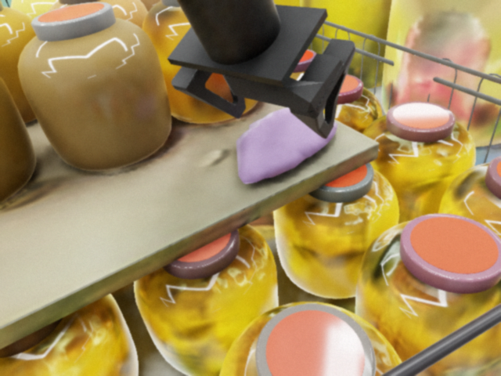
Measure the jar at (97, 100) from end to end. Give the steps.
Physical size ~ 14.6 cm
Endpoints: (72, 5), (116, 168)
Size in the image = sqrt((116 - 72)**2 + (168 - 5)**2) = 169 px
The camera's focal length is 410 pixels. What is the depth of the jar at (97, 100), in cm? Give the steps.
Distance = focal length * physical size / size in the image = 410 * 14.6 / 169 = 35.4 cm
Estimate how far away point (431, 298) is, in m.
0.291
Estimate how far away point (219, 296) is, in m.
0.318
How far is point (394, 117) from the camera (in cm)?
46.6
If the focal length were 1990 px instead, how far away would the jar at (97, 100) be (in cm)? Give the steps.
Distance = focal length * physical size / size in the image = 1990 * 14.6 / 169 = 171.9 cm
